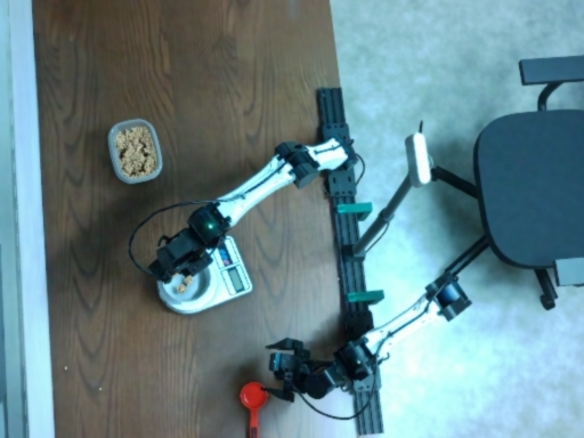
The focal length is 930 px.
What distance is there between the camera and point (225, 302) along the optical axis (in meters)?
2.362

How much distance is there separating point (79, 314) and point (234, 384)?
0.424m

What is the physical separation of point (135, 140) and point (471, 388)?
1.459 meters

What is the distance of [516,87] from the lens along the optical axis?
3.381 metres

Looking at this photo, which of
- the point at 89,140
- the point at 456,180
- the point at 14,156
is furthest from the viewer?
the point at 456,180

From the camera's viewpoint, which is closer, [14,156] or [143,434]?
[14,156]

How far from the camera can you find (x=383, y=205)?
323.2cm

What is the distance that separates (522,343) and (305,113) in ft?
4.038

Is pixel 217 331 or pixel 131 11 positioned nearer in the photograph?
pixel 217 331

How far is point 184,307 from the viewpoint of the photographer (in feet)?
7.579

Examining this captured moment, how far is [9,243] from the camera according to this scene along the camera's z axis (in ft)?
6.489

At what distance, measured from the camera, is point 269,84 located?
8.219ft

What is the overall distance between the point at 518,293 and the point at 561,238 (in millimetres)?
489

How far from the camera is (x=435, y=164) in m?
3.284

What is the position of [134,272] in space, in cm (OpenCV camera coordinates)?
(-40.0, 13.4, 235.7)

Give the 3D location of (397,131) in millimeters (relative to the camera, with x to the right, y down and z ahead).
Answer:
(373, -309, 3299)

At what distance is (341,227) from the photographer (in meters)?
2.414
